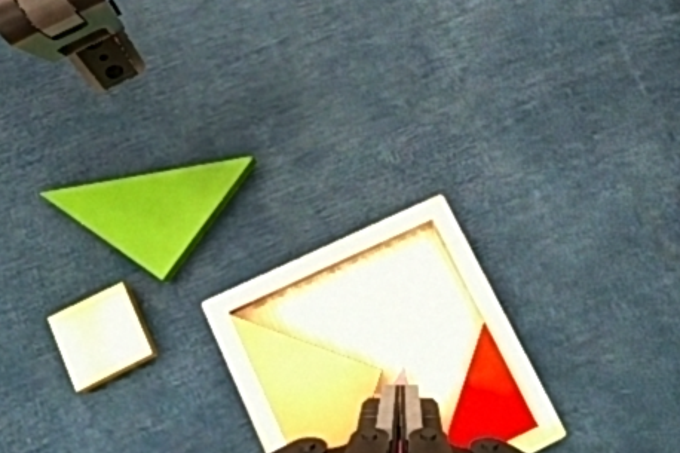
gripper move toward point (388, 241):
Left by 6 mm / up by 54 mm / forward by 62 mm.
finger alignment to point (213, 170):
Left by 85 mm / up by 85 mm.
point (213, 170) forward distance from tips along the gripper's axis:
73 mm.
